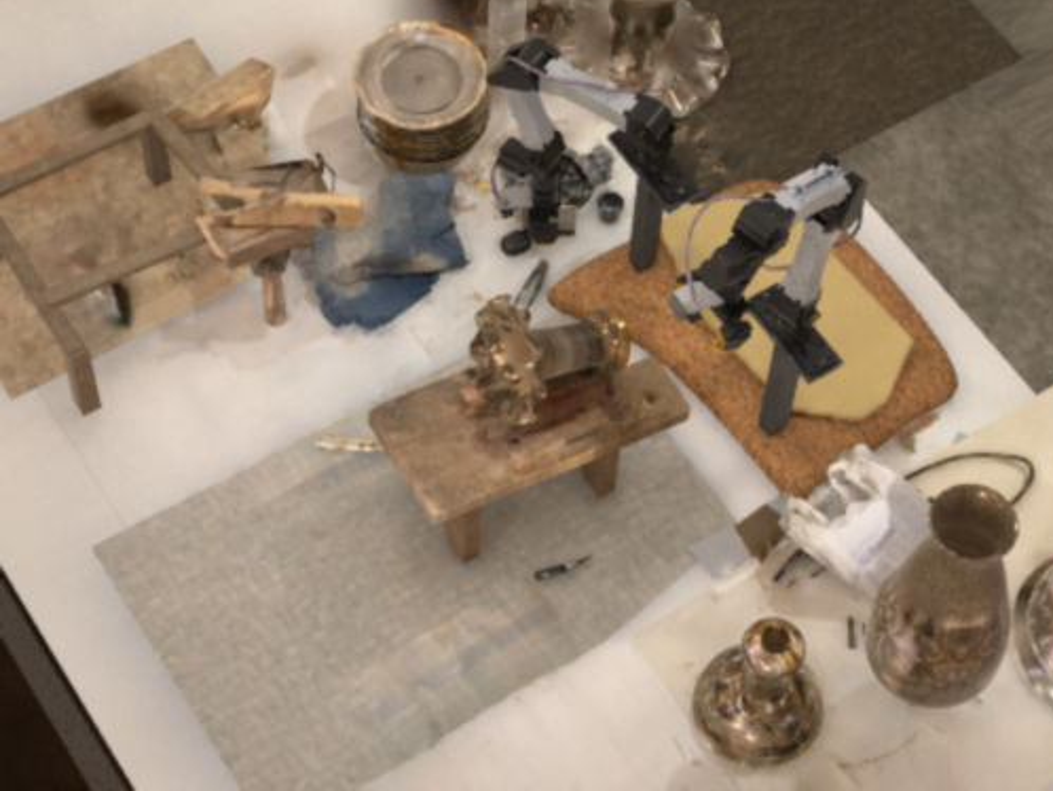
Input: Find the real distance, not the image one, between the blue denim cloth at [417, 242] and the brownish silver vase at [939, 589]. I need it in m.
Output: 1.44
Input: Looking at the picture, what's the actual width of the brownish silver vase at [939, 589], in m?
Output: 0.25
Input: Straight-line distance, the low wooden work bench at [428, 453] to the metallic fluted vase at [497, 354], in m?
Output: 0.22
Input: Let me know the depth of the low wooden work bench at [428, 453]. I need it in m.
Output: 4.42
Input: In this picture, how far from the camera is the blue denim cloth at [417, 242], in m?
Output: 4.96
